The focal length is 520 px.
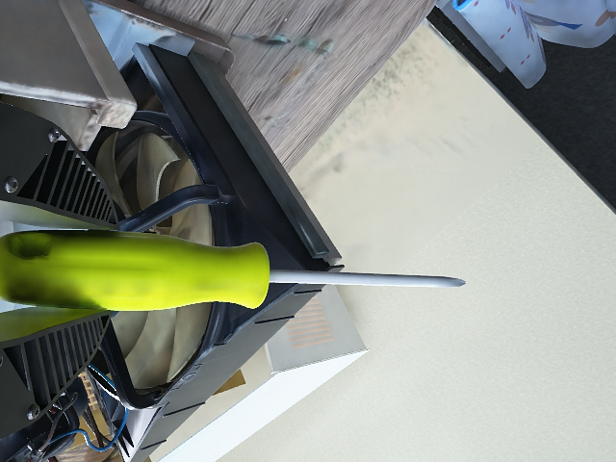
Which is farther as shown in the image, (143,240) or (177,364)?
(177,364)

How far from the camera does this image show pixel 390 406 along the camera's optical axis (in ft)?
2.538

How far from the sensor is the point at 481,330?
26.93 inches

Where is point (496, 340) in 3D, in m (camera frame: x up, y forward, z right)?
(-0.142, 0.673, 0.245)

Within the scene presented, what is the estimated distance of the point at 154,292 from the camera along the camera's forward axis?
0.169m

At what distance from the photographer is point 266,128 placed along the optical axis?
26.38 inches

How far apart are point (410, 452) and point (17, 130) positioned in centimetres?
75.4

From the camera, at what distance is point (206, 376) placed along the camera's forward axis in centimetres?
45.1

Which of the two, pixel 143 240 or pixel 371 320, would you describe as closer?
pixel 143 240

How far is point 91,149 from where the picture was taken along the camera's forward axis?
1.693 ft

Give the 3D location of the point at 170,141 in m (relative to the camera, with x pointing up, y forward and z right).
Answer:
(0.092, 0.535, -0.142)

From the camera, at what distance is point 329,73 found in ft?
2.124

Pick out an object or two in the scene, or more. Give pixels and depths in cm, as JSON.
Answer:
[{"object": "yellow-green screwdriver", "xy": [188, 266], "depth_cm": 17.4}, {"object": "white metal casing", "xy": [317, 332], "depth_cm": 68.0}]

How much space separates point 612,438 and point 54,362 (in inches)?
25.49

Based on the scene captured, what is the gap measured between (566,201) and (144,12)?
50.3 cm

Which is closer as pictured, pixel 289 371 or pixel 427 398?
pixel 289 371

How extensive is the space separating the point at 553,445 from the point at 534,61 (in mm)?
687

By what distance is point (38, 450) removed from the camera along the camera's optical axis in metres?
0.419
